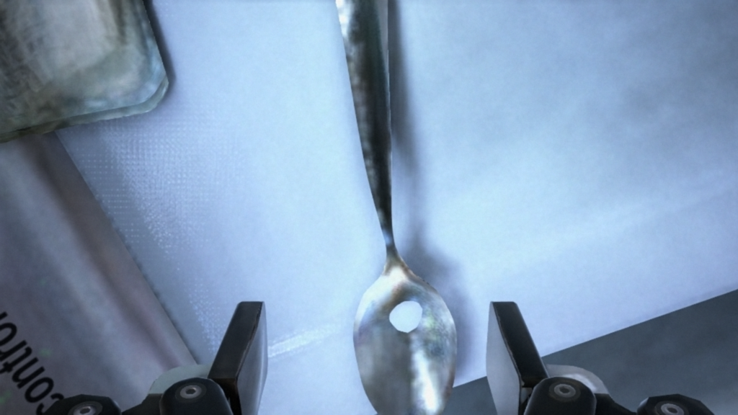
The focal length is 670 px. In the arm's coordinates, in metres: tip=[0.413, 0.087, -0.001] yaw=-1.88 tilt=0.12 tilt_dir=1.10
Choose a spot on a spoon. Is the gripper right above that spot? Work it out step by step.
Spoon: at (398, 375)
Where the gripper would land: (389, 263)
Gap right in the image ≈ 0.004 m
Gap up in the image ≈ -0.044 m
Image right, in the arm's axes = (cos(yaw), sin(yaw)) = (cos(-1.88), sin(-1.88)) = (-0.304, -0.953)
Image up, in the arm's axes = (-sin(yaw), cos(yaw)) = (0.953, -0.304)
Move = gap right × image right + gap up × image up = 0.004 × (-0.304, -0.953) + (-0.044) × (0.953, -0.304) = (-0.043, 0.010) m
New position = tip + move = (0.413, 0.087) + (-0.043, 0.010) = (0.370, 0.097) m
Length of the move = √((-0.043)² + 0.010²) = 0.044 m
Lined up (within 0.02 m)? 0.044 ≥ 0.02, so no
